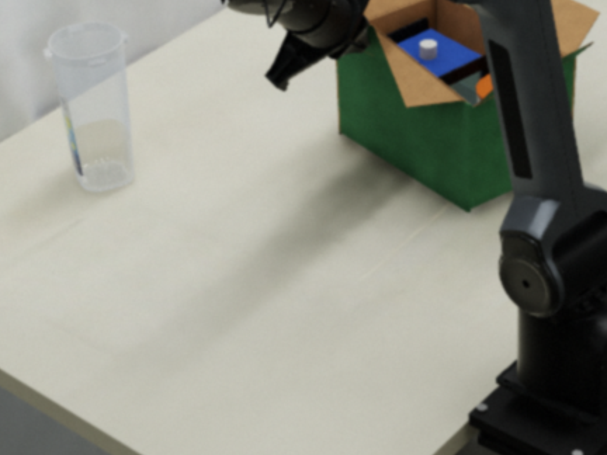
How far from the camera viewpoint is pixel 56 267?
1.593 m

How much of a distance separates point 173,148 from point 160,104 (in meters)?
0.099

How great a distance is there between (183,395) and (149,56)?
0.636m

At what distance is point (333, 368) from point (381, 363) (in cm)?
4.4

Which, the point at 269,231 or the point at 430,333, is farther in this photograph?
the point at 269,231

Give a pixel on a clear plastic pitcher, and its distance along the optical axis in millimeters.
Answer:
[87, 61], 1596 millimeters

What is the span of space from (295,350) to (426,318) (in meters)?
0.130

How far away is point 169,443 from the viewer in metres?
1.375

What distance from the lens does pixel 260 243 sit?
1610 millimetres

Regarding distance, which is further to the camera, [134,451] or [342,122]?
[342,122]

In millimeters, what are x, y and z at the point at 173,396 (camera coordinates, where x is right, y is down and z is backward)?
(-118, 153, -1424)

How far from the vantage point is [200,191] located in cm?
169.2

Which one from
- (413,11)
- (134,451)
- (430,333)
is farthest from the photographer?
(413,11)

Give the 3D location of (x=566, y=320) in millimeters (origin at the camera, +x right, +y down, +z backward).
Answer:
(211, 75, -1289)

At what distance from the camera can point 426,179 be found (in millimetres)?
1668

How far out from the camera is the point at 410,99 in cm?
156.3

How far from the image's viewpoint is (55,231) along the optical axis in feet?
5.398

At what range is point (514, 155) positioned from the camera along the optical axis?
1248mm
